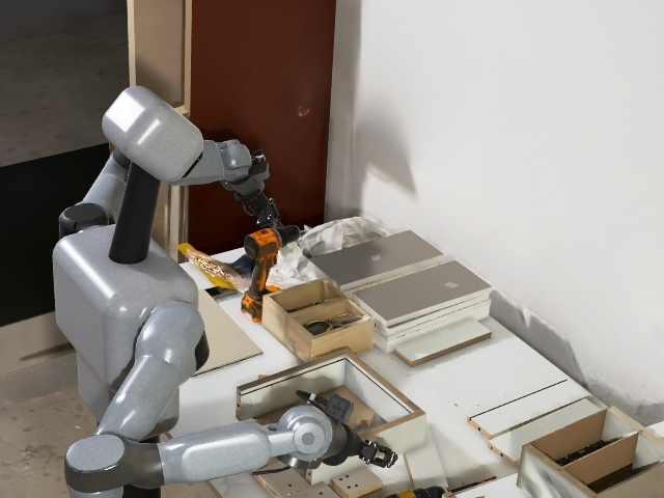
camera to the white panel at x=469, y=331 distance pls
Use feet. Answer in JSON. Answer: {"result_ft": 10.8}
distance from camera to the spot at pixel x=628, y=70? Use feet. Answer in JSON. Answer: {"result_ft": 9.8}
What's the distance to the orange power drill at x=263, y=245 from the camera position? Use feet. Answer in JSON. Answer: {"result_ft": 10.6}
